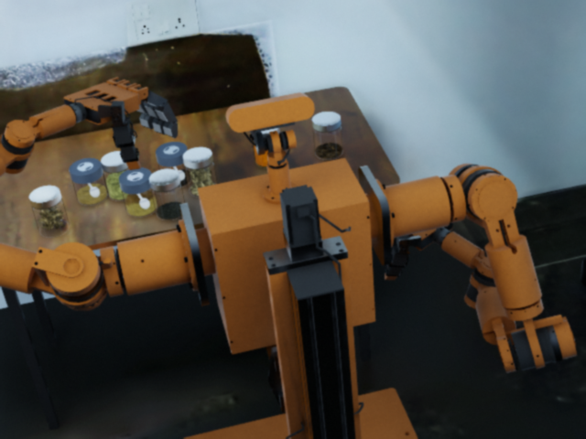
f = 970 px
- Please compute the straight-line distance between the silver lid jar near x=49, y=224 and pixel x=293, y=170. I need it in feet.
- Approximately 3.1 ft
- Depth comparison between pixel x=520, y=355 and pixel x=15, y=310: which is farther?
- Pixel x=15, y=310
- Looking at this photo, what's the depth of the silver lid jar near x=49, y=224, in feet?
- Approximately 8.4 ft
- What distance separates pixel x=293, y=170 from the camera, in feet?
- Approximately 6.2 ft
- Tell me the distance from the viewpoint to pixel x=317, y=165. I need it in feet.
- Approximately 6.2 ft
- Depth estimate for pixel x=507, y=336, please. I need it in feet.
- Approximately 6.6 ft
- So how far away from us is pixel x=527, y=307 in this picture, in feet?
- Approximately 6.4 ft
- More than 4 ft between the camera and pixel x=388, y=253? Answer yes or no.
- Yes
